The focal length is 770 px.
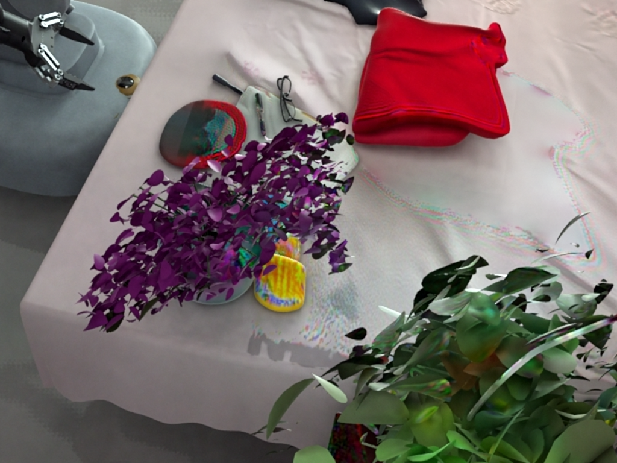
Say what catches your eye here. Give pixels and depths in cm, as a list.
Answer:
- black eyeglasses [287,114]: 159.3 cm
- bushy green houseplant [445,404]: 88.1 cm
- folded red garment [429,70]: 161.7 cm

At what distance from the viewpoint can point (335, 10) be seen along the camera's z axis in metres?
1.82

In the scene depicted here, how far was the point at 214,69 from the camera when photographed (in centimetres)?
167.1

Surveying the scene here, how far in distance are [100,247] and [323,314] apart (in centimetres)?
42.0

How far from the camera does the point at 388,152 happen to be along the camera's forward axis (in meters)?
1.58

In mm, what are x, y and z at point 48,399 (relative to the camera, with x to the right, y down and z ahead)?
(-589, 380, 1738)

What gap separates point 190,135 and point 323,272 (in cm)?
40.4

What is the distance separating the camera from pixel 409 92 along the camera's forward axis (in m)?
1.57

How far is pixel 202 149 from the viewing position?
1525mm

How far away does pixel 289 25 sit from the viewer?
1.77 meters

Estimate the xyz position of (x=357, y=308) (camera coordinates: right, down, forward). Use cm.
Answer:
(8.6, 13.7, 136.5)

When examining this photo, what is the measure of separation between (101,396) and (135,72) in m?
0.86

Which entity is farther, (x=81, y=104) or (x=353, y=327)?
(x=81, y=104)

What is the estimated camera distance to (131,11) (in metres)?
2.51

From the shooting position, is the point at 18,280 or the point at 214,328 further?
the point at 18,280

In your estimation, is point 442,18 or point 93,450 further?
point 442,18

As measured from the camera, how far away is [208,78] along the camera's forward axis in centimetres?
165.4

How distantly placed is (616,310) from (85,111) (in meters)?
1.29
